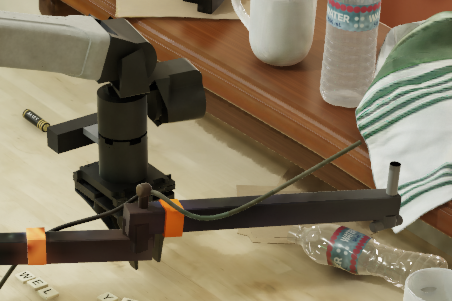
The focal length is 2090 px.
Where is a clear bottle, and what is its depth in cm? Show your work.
Pixel: (363, 248)
Endpoints: (360, 274), (371, 238)
Apparent size = sqrt((371 - 360)^2 + (274 - 238)^2) = 38 px
True size: about 4.6 cm
Distance = focal length * true size / apparent size = 2090 * 4.6 / 38 = 253.0 cm
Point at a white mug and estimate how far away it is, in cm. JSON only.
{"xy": [281, 19], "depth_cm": 258.1}
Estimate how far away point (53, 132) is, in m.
2.443
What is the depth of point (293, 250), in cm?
255.2
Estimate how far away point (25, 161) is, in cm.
272.3
